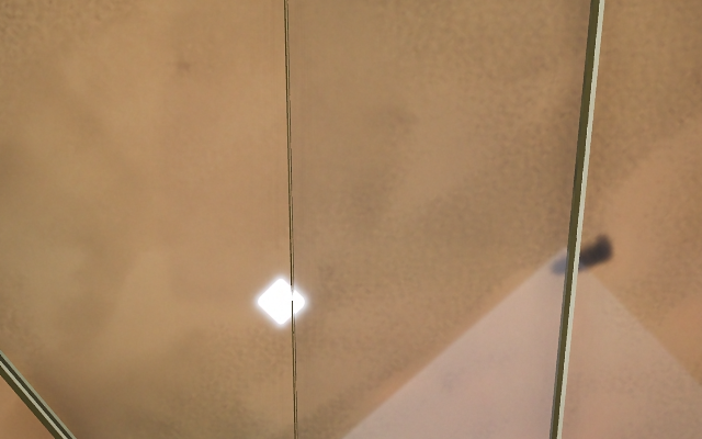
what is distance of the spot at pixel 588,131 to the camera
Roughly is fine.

0.13 meters

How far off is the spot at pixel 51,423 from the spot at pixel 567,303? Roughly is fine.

0.11 meters

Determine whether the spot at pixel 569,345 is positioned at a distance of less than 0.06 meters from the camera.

no

